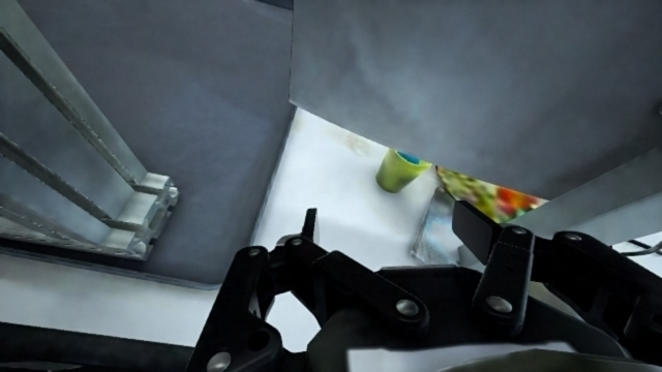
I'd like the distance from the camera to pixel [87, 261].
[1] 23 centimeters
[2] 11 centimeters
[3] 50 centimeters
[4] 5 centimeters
1
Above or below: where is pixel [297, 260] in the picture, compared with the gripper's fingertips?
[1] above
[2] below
2
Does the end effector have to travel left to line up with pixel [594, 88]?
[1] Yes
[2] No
2
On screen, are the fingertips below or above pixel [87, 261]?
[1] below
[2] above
2
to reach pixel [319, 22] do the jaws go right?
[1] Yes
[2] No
2
